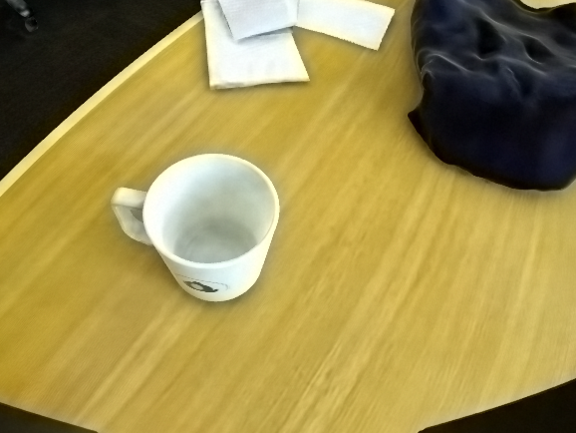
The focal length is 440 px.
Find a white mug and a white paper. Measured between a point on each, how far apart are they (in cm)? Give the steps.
White mug: pixel (202, 211), depth ≈ 37.6 cm
White paper: pixel (335, 18), depth ≈ 57.5 cm
Difference across the image ≈ 32.0 cm
Depth difference = 57.5 - 37.6 = 19.9 cm
Distance = √(difference across the image² + depth difference²) = √(32.0² + 19.9²) = 37.7 cm
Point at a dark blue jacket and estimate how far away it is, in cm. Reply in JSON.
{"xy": [487, 112], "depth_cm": 40.8}
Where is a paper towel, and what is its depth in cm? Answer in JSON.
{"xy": [244, 9], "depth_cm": 54.8}
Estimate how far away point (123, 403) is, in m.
0.314
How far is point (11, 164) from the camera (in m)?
1.385
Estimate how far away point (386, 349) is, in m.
0.339
